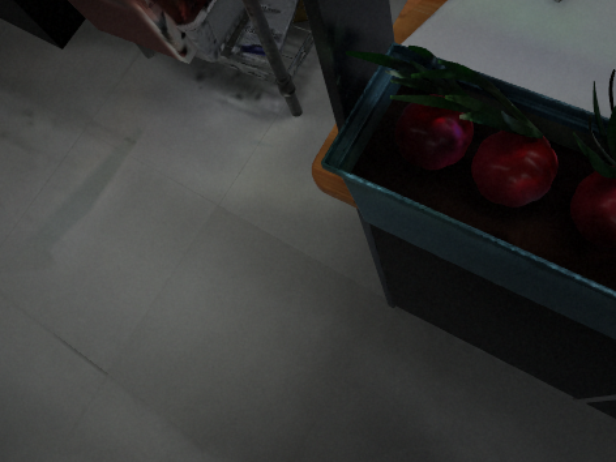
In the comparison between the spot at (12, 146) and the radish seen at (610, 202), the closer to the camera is the radish seen at (610, 202).
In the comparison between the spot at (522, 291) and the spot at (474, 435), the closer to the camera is the spot at (522, 291).
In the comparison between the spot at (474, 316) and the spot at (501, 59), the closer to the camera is the spot at (501, 59).
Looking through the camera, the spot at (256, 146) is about 122.6 centimetres away.
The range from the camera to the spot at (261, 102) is 125.7 centimetres.
